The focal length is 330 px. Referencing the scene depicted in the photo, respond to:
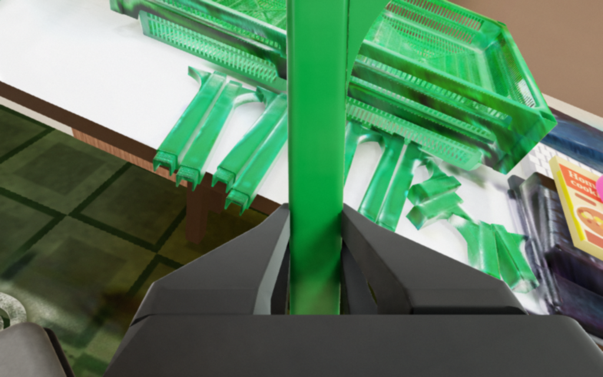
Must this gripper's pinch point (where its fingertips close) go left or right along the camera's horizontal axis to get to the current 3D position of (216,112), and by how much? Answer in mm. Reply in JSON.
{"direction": "left", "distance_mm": 94}

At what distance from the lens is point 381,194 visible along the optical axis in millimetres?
330

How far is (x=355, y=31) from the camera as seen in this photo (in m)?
0.099

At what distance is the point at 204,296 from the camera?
0.175 feet

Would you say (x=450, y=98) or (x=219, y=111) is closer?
(x=219, y=111)

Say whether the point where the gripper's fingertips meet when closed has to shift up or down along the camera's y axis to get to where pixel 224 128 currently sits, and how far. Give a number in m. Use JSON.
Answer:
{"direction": "up", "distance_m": 0.074}

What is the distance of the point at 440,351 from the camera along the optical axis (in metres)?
0.047

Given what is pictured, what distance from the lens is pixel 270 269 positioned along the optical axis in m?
0.069

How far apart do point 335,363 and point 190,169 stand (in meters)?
0.264

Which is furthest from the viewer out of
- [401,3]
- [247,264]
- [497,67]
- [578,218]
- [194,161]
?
[401,3]

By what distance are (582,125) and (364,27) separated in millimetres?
690

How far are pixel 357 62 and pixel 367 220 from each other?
32.5 centimetres

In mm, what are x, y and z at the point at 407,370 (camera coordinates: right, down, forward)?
(14, 25, 45)

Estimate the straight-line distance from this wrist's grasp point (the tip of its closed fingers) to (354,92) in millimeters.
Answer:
296

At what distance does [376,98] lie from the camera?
390mm

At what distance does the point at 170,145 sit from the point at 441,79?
28.4cm

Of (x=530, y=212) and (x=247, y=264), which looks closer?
(x=247, y=264)

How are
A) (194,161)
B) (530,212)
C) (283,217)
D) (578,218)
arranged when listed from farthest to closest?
(530,212)
(578,218)
(194,161)
(283,217)

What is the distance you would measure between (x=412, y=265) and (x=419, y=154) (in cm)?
35.9

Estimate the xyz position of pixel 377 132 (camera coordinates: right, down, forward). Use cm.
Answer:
(9.3, -6.9, 40.6)

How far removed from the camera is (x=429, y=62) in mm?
522

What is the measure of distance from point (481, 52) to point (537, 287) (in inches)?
18.71

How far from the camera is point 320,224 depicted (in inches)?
4.51

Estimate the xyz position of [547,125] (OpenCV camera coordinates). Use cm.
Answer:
(26.0, -6.7, 35.1)

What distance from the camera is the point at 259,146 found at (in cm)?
34.2

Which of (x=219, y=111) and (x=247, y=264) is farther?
(x=219, y=111)

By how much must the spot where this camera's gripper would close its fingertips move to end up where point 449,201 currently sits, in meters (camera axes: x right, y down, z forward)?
(0.152, 0.002, 0.219)
